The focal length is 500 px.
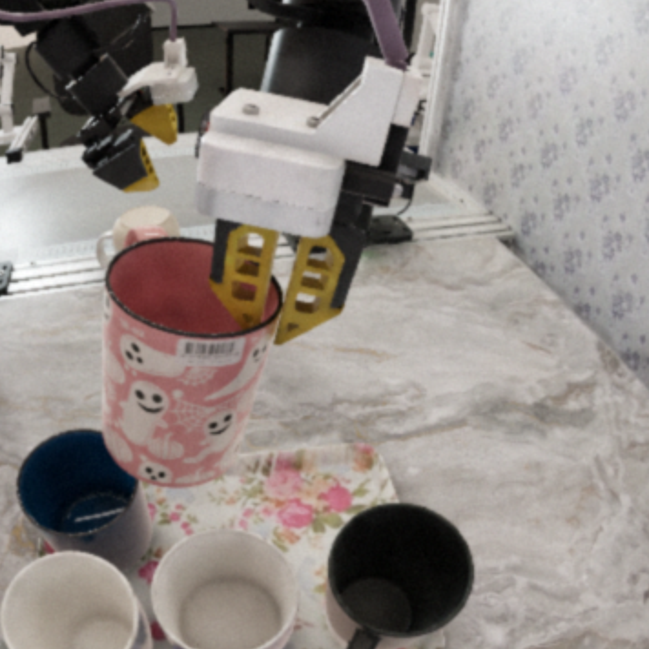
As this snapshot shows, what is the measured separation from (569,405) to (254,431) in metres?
0.353

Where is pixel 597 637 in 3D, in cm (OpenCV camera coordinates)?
(22.9, 26.2, 31.5)

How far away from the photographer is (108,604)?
0.920 feet

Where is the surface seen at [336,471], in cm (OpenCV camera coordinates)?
(1.2, 13.1, 43.2)

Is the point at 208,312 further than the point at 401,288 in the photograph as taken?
No

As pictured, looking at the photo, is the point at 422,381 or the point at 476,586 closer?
the point at 476,586

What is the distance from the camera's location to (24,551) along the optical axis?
32.6cm

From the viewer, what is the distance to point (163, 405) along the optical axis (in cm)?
21.9

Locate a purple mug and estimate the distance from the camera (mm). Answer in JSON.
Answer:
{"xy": [216, 606], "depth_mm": 313}

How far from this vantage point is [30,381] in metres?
0.465

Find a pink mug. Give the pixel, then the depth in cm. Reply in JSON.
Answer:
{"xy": [188, 374], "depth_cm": 20.9}

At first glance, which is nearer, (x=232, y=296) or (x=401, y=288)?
(x=232, y=296)

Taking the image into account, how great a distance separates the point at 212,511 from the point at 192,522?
0.019 meters

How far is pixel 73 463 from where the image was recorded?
13.60 inches

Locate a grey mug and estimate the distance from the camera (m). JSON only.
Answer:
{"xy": [55, 624], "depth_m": 0.256}

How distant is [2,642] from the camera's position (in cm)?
20.0

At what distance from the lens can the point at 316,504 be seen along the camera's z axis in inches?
15.88

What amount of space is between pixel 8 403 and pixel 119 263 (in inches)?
12.85

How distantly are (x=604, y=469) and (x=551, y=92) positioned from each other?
0.564 meters

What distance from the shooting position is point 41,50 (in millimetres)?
381
